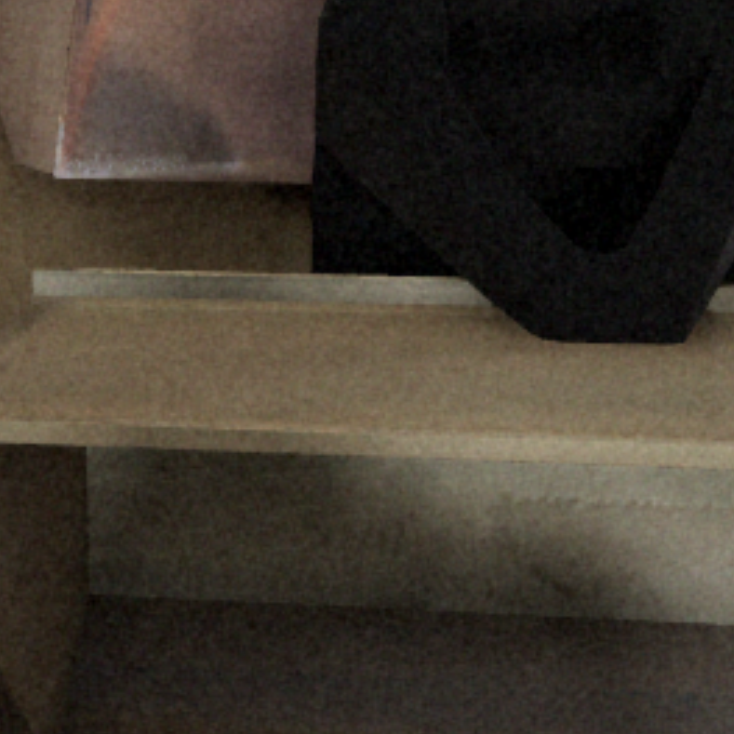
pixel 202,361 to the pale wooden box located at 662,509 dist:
0.07 m
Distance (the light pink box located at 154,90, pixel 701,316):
0.29 m
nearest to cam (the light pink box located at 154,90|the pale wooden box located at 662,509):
the pale wooden box
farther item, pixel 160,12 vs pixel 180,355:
pixel 160,12
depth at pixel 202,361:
0.17 m
